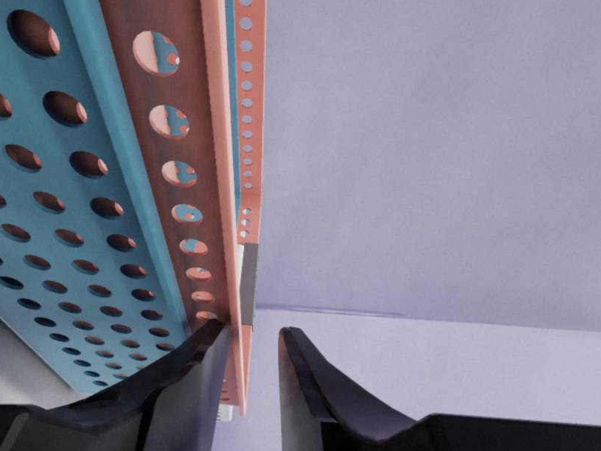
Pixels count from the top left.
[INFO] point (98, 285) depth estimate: 5.1 inches
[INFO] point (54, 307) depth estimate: 5.4 inches
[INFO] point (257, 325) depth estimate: 30.8 inches
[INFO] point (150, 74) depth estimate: 2.8 inches
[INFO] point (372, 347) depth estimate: 30.3 inches
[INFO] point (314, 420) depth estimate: 2.8 inches
